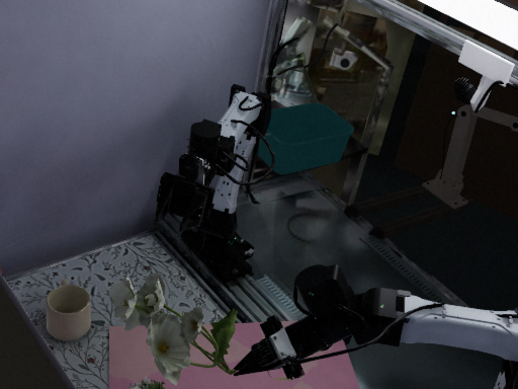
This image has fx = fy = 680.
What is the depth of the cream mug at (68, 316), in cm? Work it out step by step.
True size ≈ 11.8 cm
Edges: (68, 284), (68, 340)
Size in the image = 340 - 284 = 56 px
Distance from the camera = focal length * true size / size in the image = 680 * 11.8 / 56 = 143.3 cm
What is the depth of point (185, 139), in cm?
178.1
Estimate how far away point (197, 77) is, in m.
1.687
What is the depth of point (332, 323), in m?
1.072
